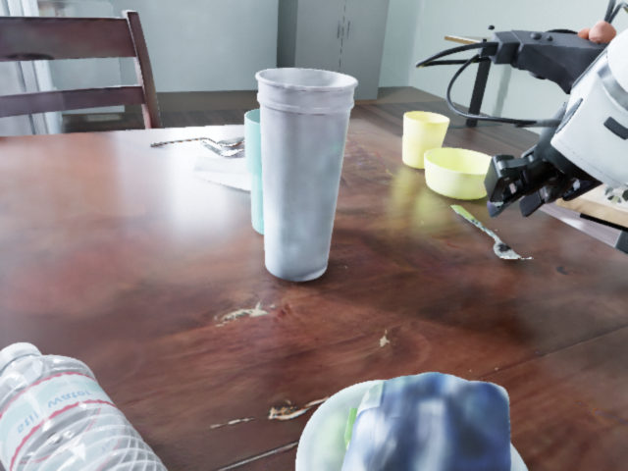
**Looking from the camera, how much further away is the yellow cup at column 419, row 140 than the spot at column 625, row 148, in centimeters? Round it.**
44

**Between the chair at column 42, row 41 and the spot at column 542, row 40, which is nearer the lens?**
spot at column 542, row 40

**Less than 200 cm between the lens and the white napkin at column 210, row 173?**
yes

